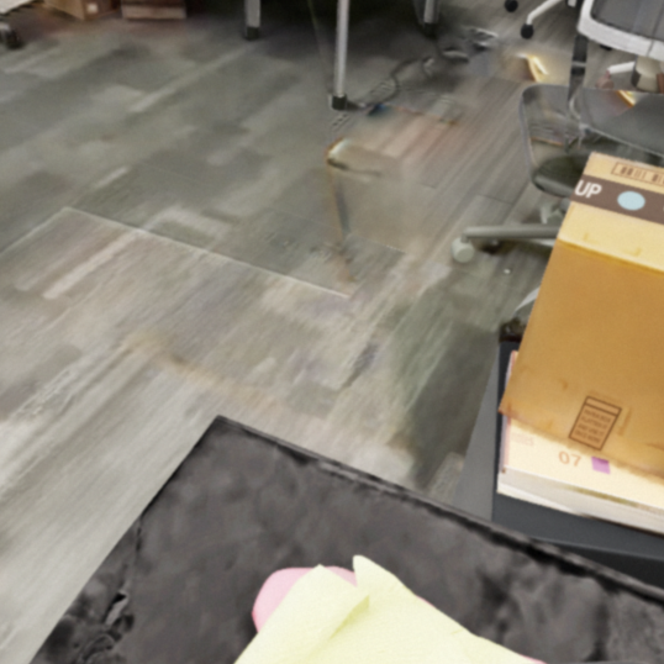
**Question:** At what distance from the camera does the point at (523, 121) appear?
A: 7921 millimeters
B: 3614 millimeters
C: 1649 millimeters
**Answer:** C

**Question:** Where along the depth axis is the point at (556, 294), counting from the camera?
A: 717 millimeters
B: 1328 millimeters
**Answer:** A

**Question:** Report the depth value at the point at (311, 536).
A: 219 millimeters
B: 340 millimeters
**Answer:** B

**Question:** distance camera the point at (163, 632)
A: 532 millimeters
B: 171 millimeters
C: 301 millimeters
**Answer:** C

